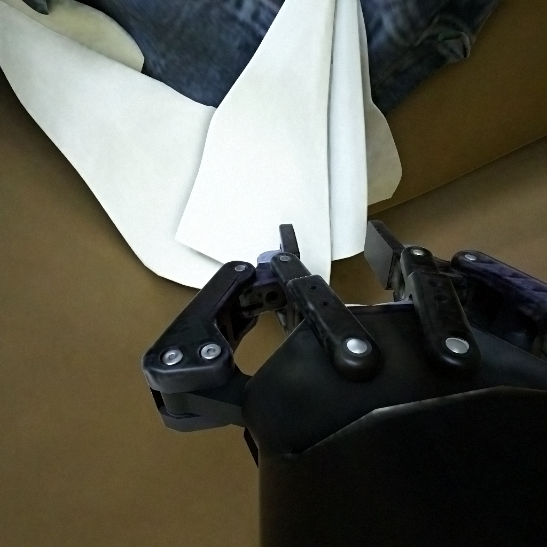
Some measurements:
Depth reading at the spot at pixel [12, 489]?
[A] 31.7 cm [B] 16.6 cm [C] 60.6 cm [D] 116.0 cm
[B] 16.6 cm
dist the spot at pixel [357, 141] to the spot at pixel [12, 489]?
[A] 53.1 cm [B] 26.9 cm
[B] 26.9 cm
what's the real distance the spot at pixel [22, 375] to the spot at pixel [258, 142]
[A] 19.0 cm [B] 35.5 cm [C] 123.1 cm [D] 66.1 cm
[A] 19.0 cm
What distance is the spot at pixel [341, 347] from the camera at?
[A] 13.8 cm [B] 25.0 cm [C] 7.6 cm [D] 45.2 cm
[C] 7.6 cm
